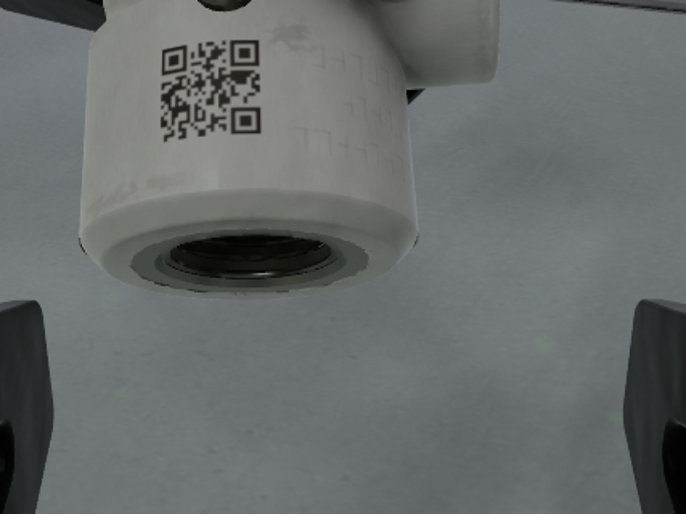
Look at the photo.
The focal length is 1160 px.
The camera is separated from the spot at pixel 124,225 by 12.2 centimetres.
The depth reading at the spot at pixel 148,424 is 29.5 centimetres.
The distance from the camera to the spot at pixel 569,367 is 30.4 centimetres.
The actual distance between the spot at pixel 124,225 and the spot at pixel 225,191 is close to 1.3 centimetres.
